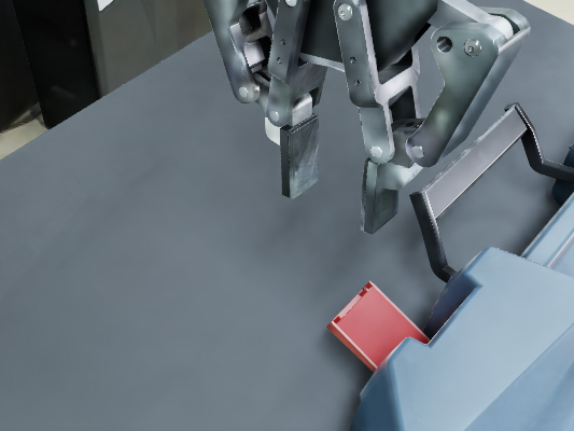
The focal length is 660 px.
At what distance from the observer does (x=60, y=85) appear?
130.6cm

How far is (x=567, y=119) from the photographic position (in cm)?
53.0

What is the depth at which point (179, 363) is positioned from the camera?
36.6cm

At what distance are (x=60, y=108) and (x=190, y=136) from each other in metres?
0.99

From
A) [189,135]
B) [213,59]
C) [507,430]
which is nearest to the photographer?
[507,430]

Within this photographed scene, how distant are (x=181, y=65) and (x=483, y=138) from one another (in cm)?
24.5

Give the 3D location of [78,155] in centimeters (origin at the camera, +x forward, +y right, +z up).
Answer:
(45.1, -14.4, 4.1)

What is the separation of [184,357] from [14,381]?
91 millimetres

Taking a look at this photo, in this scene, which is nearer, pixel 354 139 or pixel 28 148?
pixel 28 148

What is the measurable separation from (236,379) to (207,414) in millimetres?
25

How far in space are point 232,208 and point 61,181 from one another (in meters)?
0.12

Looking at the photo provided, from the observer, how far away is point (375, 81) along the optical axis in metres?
0.25

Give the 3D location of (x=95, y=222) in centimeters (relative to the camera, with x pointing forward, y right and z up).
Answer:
(41.8, -12.2, -0.4)

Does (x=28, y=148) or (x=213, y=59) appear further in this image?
(x=213, y=59)

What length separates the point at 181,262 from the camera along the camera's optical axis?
1.335 feet

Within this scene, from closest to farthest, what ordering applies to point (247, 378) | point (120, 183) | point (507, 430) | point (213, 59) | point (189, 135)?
point (507, 430) < point (247, 378) < point (120, 183) < point (189, 135) < point (213, 59)

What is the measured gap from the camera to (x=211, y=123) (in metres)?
0.48

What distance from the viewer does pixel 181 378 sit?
36.0 cm

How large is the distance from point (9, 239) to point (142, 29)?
0.99 m

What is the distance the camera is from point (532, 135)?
43.3 cm

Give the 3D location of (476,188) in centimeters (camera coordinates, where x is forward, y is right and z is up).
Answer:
(47.3, 13.5, 2.0)

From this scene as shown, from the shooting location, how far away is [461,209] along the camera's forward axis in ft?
1.50

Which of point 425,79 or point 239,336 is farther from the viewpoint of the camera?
point 425,79
